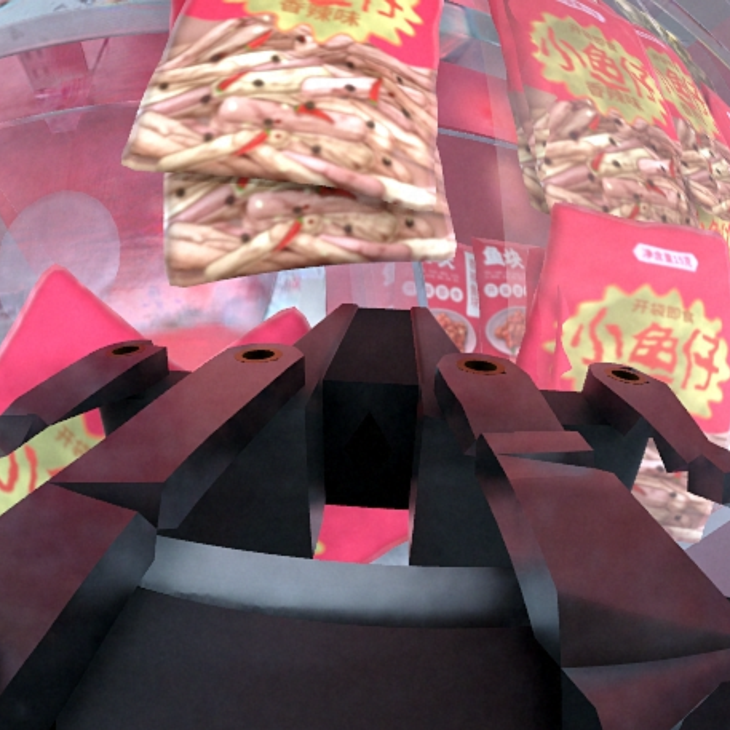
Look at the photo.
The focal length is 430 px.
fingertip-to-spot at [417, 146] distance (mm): 55
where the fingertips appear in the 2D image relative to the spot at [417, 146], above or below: below
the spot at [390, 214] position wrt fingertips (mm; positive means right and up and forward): (+2, +35, +7)
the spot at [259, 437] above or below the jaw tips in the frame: below
